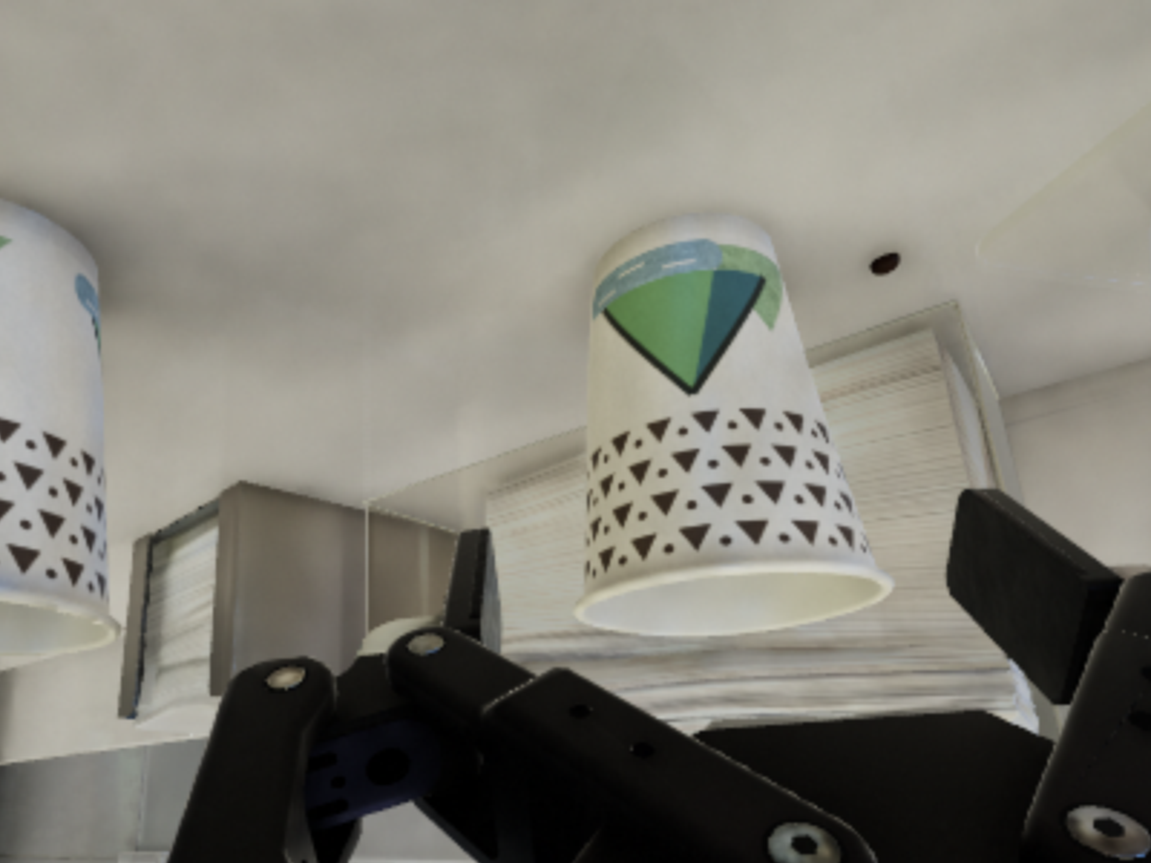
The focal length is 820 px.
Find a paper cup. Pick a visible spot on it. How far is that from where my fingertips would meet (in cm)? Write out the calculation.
Where the fingertips would meet: at (706, 526), depth ≈ 16.8 cm
Paper cup: at (674, 398), depth ≈ 22.1 cm
Ahead = object depth − fingertip depth = 22.1 − 16.8 = 5.3 cm
Right of the fingertips ≈ 0.5 cm
Down from the fingertips ≈ -3.5 cm
Distance = √(ahead² + right² + down²) = √(5.3² + 0.5² + (-3.5)²) = 6.4 cm
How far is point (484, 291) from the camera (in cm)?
27.8
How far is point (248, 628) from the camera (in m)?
0.412
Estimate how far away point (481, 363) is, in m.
0.325
